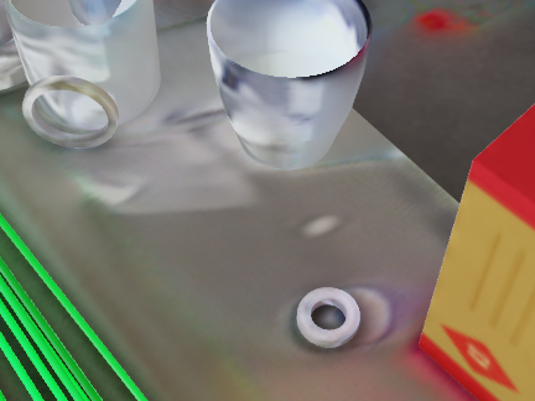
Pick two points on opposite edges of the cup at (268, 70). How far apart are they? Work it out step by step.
Actual size ≈ 8.9 cm
Edge pixels: (213, 70), (364, 70)
Size in the image = 364 - 213 = 151 px
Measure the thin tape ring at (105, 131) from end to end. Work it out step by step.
Actual size ≈ 5.9 cm
Edge pixels: (24, 96), (116, 127)
Size in the image = √((116 - 24)² + (127 - 96)²) = 97 px
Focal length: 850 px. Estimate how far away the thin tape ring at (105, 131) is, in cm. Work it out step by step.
Depth = focal length · actual size / size in the image = 850 · 5.9 / 97 = 51.7 cm
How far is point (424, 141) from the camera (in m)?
1.683
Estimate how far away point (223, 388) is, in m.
0.463
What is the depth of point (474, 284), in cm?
40.4
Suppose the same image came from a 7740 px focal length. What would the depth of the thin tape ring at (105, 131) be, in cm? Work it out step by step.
Depth = focal length · actual size / size in the image = 7740 · 5.9 / 97 = 470.8 cm
